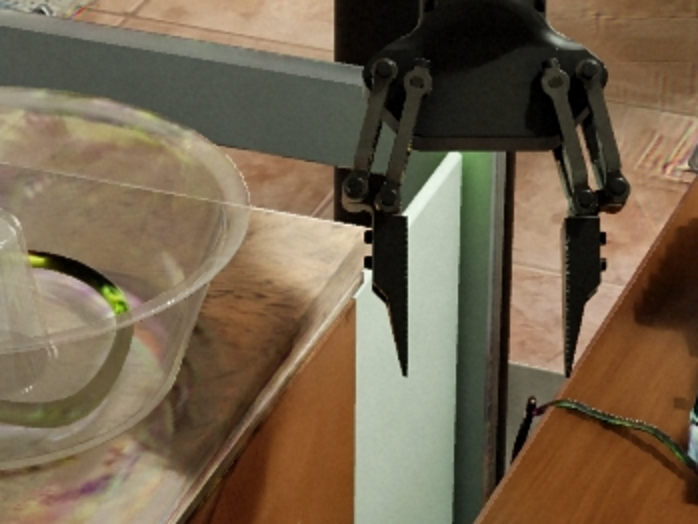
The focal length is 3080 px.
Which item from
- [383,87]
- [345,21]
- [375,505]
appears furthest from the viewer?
[345,21]

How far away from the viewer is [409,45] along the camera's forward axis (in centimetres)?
117.7

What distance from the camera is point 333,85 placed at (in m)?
1.546

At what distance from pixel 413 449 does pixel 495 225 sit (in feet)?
0.392

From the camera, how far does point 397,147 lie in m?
1.161

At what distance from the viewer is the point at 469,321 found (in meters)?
1.583

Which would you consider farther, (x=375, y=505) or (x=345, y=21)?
(x=345, y=21)

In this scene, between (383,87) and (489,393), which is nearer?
(383,87)

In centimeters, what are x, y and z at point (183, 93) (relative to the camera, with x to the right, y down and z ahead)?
(-8.5, -8.7, 158.0)

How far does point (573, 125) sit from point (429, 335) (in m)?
0.388

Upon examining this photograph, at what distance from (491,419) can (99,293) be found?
37.6 cm

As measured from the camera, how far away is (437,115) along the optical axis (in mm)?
1171

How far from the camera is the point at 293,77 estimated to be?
5.093 feet

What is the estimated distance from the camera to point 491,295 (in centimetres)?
157.2

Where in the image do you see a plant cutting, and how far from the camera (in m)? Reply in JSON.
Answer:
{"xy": [87, 271], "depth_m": 1.293}

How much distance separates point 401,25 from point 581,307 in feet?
3.095

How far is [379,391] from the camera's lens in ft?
4.837

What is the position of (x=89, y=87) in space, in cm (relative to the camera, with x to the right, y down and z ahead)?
(-13.5, -9.1, 159.9)
